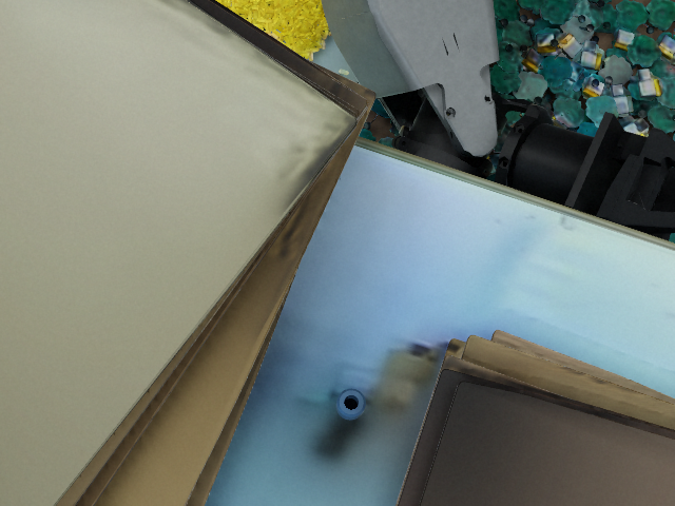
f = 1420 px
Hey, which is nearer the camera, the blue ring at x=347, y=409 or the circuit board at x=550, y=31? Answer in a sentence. The blue ring is nearer the lens.
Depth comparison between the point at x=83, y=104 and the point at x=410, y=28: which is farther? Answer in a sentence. That's the point at x=410, y=28.
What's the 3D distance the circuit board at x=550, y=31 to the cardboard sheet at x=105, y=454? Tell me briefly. Somewhere around 64.9 centimetres.
